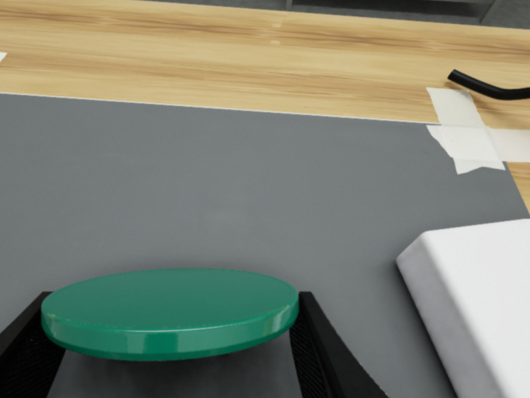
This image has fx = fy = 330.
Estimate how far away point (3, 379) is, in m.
0.091
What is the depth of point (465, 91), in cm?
23.9
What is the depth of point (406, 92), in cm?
23.9
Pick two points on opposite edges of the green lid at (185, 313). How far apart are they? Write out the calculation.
True span ≈ 7.2 cm
Opposite edges: (41, 321), (299, 308)
Span in the image = sqrt((299 - 41)^2 + (321 - 308)^2) = 258 px
